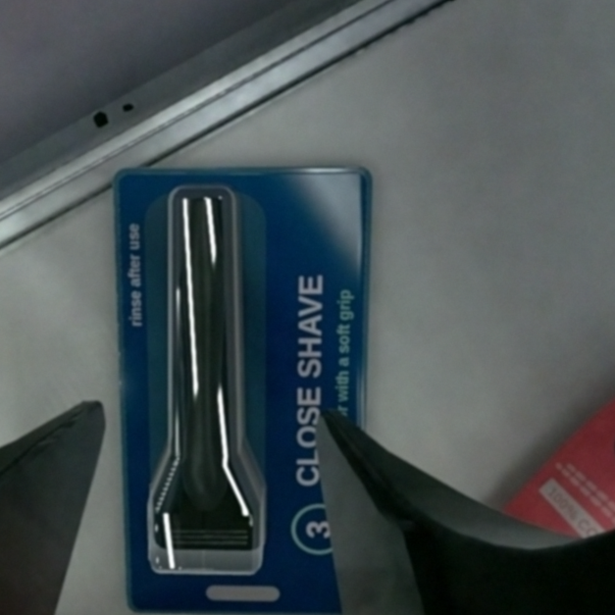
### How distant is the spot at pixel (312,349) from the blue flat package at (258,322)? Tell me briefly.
About 1.0 in, straight-line.

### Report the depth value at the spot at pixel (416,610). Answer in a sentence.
The depth is 3.0 in.

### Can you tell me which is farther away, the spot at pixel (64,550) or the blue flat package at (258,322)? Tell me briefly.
the blue flat package at (258,322)

